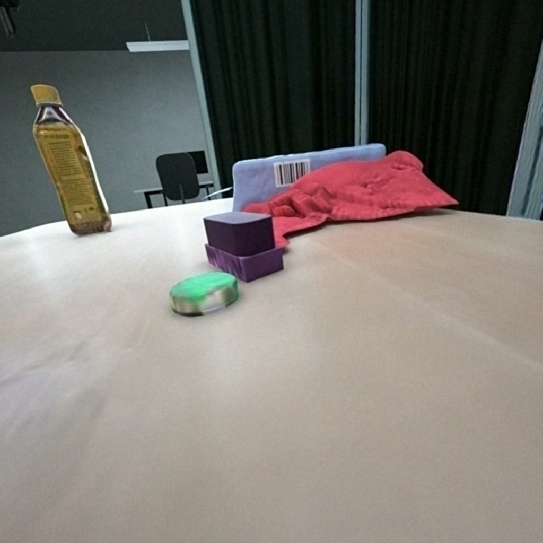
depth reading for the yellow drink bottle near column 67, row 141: 38.3 centimetres
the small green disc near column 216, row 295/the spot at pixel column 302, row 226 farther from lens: the spot at pixel column 302, row 226
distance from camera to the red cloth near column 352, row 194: 29.4 centimetres
